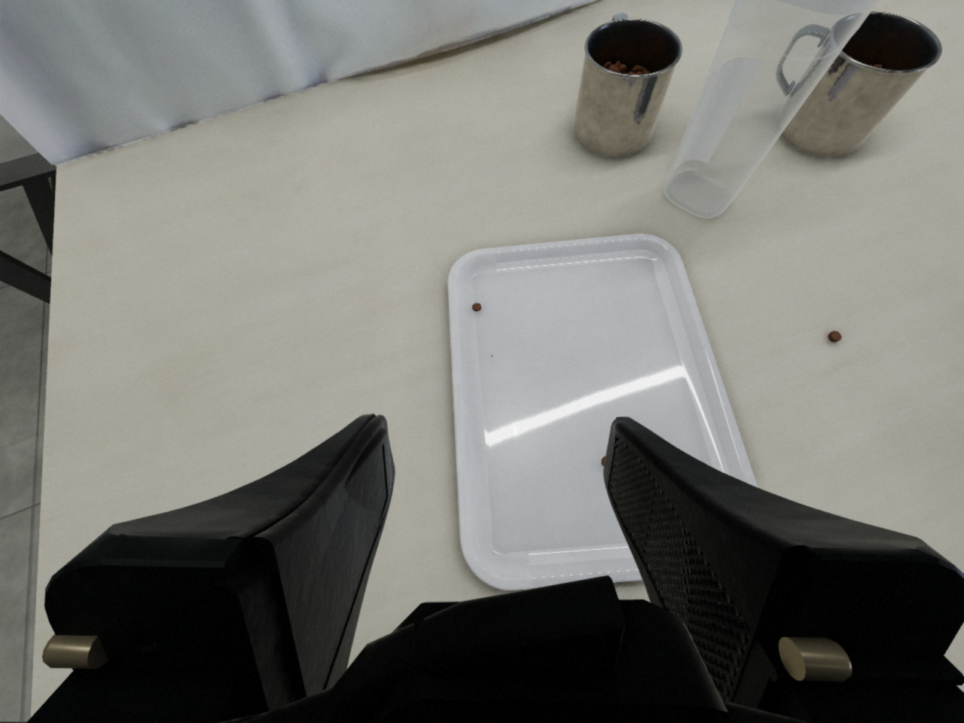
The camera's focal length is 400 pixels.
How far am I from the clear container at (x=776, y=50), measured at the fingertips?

approximately 28.9 centimetres

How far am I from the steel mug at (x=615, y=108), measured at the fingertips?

approximately 36.0 centimetres

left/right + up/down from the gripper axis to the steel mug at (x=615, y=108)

right 11.0 centimetres, up 15.2 centimetres

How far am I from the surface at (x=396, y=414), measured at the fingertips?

approximately 20.0 centimetres

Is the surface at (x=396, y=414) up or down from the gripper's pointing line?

down

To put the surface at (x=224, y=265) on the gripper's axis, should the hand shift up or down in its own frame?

up

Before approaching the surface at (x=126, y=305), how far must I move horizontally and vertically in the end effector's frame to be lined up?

left 32.7 centimetres, down 1.3 centimetres

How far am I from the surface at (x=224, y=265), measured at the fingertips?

approximately 37.0 centimetres

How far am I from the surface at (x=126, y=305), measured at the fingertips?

approximately 41.2 centimetres

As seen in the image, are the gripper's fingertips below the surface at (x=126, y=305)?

yes

